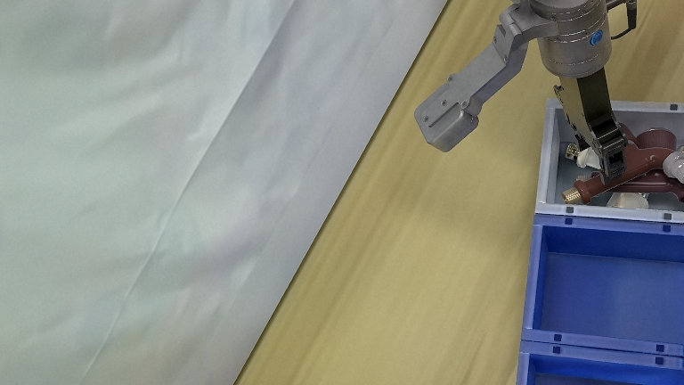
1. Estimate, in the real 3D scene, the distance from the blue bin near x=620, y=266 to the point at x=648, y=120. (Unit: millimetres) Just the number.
146
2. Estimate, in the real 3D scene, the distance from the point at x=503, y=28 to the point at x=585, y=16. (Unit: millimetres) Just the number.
66
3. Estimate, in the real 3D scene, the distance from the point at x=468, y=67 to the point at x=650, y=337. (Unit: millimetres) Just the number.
340
